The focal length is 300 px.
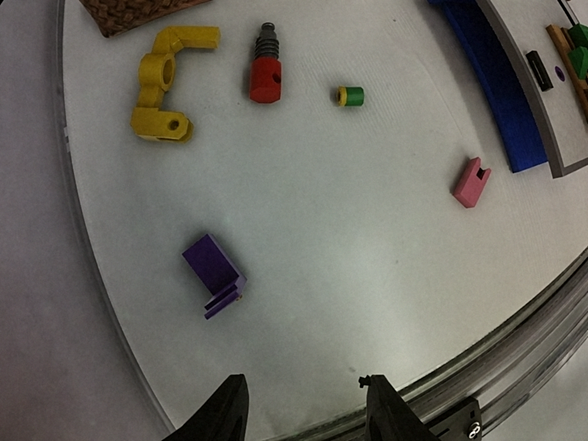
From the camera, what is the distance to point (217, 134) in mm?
223

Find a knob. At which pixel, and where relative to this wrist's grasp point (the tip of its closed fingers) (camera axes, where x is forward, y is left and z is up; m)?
(354,92), offset (0.128, -0.045, 0.161)

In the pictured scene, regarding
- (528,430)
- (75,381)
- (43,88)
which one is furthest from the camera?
(528,430)

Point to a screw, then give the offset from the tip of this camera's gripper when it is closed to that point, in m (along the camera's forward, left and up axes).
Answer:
(271, 78), offset (0.112, 0.019, 0.164)

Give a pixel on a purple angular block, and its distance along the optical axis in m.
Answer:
(225, 278), 0.199 m

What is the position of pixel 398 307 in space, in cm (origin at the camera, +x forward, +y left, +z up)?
(23.0, -8.7, -7.3)

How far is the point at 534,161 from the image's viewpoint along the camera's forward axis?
0.240 metres

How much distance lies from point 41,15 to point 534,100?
0.506 meters

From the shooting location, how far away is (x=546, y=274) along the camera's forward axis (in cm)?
25.0

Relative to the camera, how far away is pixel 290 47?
23.2 cm

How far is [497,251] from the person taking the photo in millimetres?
243

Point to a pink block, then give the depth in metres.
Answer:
(469,199), 0.227 metres

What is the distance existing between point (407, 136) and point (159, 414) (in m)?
0.347

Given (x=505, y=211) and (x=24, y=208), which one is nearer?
(x=24, y=208)

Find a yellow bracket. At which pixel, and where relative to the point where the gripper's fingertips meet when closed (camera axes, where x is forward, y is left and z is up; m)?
(153, 125), offset (0.106, 0.107, 0.129)

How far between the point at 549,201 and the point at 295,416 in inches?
13.95

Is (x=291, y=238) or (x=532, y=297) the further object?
(x=532, y=297)

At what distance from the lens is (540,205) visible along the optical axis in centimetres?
25.2

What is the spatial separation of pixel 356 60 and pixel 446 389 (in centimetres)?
33.0

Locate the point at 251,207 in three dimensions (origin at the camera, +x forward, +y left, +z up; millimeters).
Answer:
(223, 32, 10)

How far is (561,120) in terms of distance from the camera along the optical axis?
6.87 inches

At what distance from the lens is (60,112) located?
0.737ft
